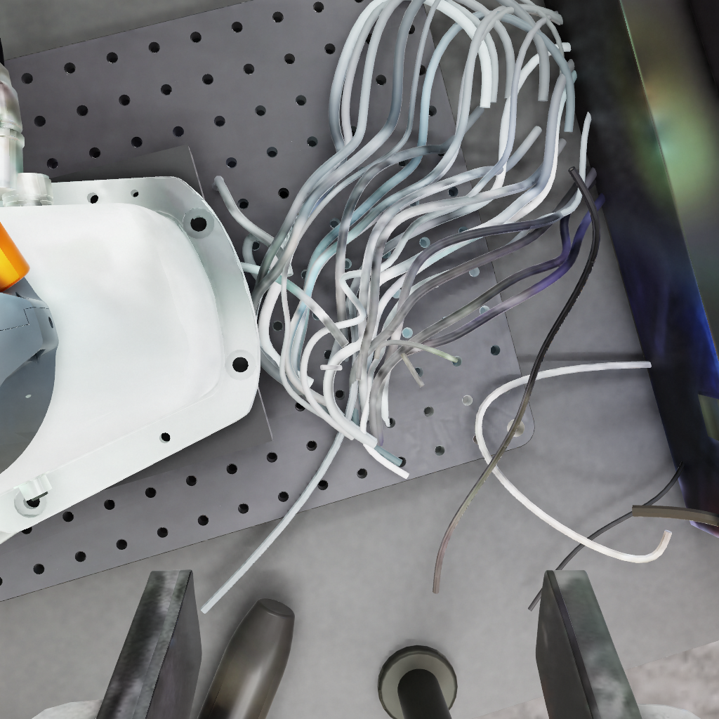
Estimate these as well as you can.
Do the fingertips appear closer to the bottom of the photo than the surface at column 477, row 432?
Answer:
Yes.
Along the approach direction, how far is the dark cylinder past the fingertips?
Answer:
0.231 metres.
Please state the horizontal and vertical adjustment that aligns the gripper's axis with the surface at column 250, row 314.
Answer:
Left by 0.060 metres and down by 0.068 metres.
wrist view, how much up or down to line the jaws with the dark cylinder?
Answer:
Down by 0.269 metres.
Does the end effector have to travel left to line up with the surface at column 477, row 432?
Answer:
No.
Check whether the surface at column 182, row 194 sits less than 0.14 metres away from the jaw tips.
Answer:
No.
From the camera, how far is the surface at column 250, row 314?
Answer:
0.436 metres.
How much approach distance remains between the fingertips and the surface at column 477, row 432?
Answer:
0.299 metres.
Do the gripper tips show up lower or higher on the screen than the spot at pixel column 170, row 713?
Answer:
Higher.
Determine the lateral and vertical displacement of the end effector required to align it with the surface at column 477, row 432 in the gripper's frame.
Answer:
Right by 0.070 metres and down by 0.148 metres.
